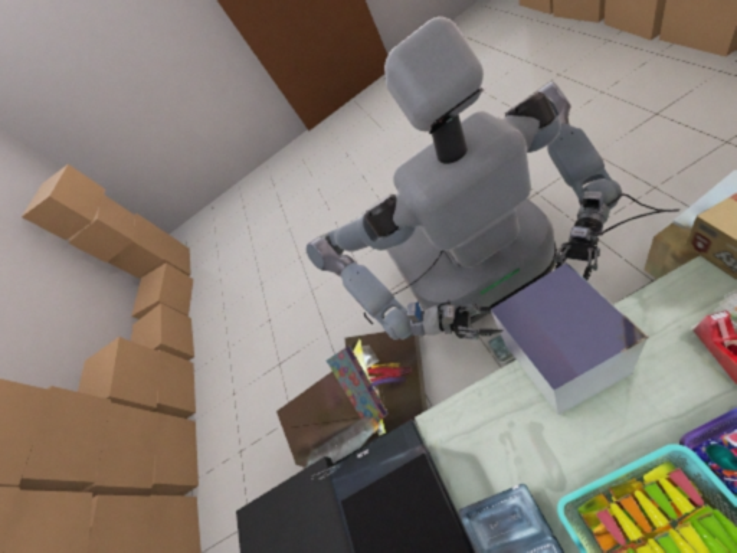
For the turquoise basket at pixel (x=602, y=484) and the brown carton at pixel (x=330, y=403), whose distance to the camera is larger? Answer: In this photo, of the turquoise basket at pixel (x=602, y=484) and the brown carton at pixel (x=330, y=403), the more distant one is the brown carton.
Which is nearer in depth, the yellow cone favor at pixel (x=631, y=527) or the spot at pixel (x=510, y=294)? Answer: Weighing the yellow cone favor at pixel (x=631, y=527) against the spot at pixel (x=510, y=294) for camera distance, the nearer is the yellow cone favor at pixel (x=631, y=527).
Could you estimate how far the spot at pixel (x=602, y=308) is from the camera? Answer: From the viewpoint of this photo, the spot at pixel (x=602, y=308) is 79.2 centimetres away.
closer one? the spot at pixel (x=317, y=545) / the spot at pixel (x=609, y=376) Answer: Between the spot at pixel (x=317, y=545) and the spot at pixel (x=609, y=376), the one more in the foreground is the spot at pixel (x=609, y=376).
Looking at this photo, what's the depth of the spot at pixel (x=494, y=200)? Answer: Seen from the camera, the spot at pixel (x=494, y=200) lies at a depth of 87.0 centimetres.
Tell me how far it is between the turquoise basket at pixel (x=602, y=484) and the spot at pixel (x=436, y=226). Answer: The straight-line distance between the turquoise basket at pixel (x=602, y=484) and the spot at pixel (x=436, y=226) is 69.6 centimetres.
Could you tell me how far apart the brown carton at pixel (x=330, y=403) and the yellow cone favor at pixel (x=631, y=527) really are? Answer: Taking depth into account, the brown carton at pixel (x=330, y=403) and the yellow cone favor at pixel (x=631, y=527) are 91.8 centimetres apart.
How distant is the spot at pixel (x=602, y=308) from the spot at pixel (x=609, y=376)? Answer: As the crow flies, the spot at pixel (x=609, y=376) to the spot at pixel (x=602, y=308) is 19.3 centimetres.
